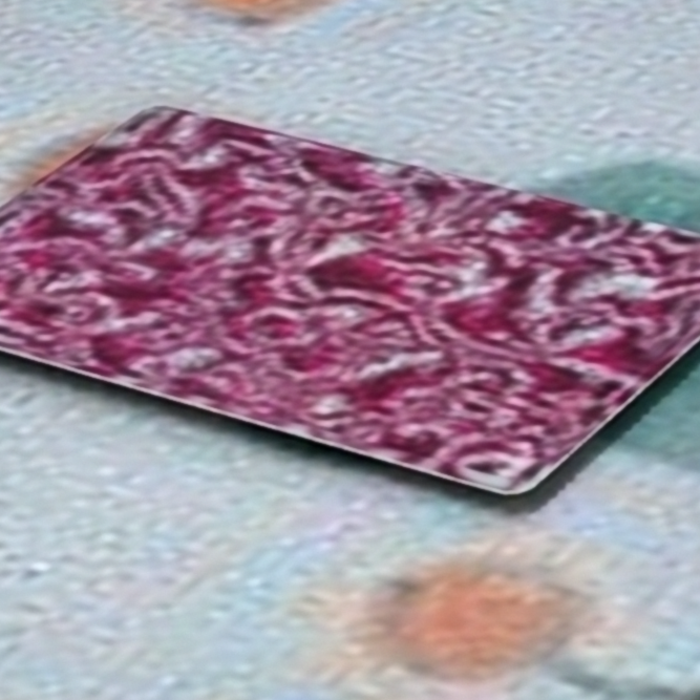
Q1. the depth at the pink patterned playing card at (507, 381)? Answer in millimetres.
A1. Approximately 436 millimetres.

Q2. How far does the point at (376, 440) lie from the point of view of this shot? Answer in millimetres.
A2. Approximately 427 millimetres.

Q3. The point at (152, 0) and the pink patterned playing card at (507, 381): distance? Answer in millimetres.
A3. Approximately 118 millimetres.

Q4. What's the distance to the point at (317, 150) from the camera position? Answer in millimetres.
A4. Approximately 486 millimetres.

